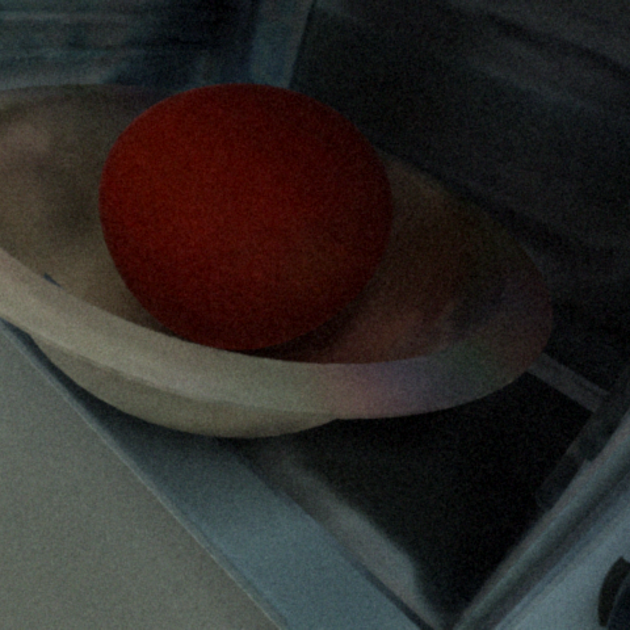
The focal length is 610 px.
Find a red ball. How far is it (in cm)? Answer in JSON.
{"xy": [268, 218], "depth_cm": 13.3}
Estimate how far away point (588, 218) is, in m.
0.231
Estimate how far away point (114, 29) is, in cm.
28.1
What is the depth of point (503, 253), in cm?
16.5
